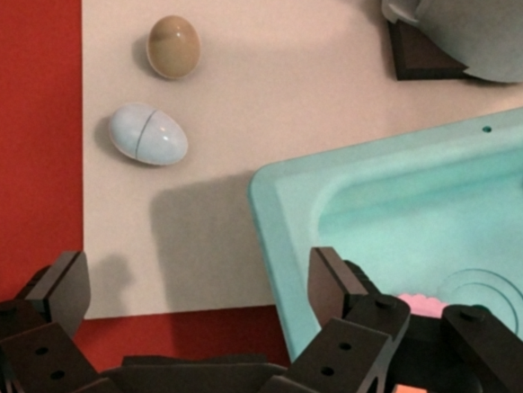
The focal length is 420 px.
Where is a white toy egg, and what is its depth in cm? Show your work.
Location: (156, 132)
Endpoints: (111, 116), (185, 153)
Size in the image = √((185 − 111)² + (153 − 116)²) = 83 px
Real size ≈ 5.9 cm
Distance = focal length × real size / size in the image = 420 × 5.9 / 83 = 29.9 cm
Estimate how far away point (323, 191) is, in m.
0.205
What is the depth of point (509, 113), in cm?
22.1
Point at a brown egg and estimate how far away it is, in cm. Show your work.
Location: (182, 52)
Endpoints: (146, 46), (201, 46)
Size in the image = 201 − 146 = 55 px
Real size ≈ 4.2 cm
Distance = focal length × real size / size in the image = 420 × 4.2 / 55 = 32.1 cm
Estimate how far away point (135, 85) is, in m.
0.343
